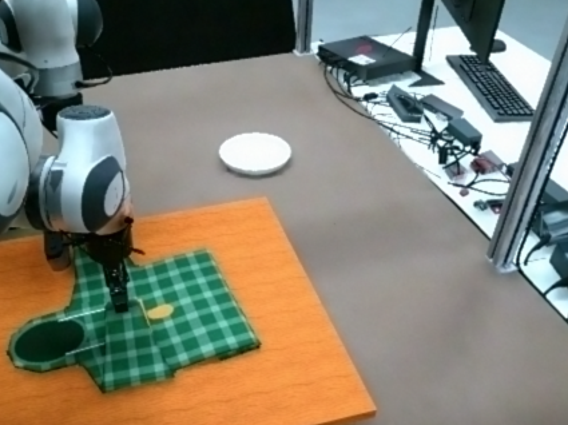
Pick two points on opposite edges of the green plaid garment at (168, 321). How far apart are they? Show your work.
Actual size: about 37.5 cm
Edge pixels: (36, 317), (249, 324)
Size in the image = sqrt((249 - 36)^2 + (324 - 317)^2) = 213 px
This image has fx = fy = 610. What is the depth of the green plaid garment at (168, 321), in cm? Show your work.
Depth = focal length * actual size / size in the image = 610 * 37.5 / 213 = 107.4 cm
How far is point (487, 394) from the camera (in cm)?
105.2
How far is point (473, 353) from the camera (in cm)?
112.0
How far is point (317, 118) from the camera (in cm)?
177.9
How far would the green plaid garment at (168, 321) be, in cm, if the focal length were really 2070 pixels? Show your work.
Depth = focal length * actual size / size in the image = 2070 * 37.5 / 213 = 364.4 cm
